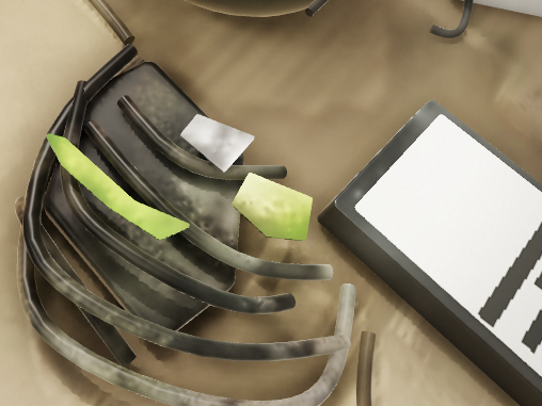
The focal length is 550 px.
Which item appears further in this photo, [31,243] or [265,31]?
[265,31]

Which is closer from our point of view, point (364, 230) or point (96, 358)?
point (96, 358)

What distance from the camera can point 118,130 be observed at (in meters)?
0.237

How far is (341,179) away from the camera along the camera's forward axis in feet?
0.905

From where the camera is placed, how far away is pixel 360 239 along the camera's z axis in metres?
0.249

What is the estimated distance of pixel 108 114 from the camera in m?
0.239

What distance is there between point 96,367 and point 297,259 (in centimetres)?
10.2

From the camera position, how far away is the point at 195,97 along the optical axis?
27.0 centimetres

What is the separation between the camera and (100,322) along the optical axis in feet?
0.663

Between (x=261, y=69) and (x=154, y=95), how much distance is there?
65 mm

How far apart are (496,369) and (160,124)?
18.1 cm

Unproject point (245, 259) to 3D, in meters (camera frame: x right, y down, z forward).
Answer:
(-0.010, 0.022, 0.218)

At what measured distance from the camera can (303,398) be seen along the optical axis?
20.7 centimetres

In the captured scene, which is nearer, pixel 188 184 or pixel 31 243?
pixel 31 243

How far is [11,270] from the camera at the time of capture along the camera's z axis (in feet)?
0.715

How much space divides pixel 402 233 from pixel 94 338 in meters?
0.138

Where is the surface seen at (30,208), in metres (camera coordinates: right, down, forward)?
(-0.092, 0.002, 0.203)
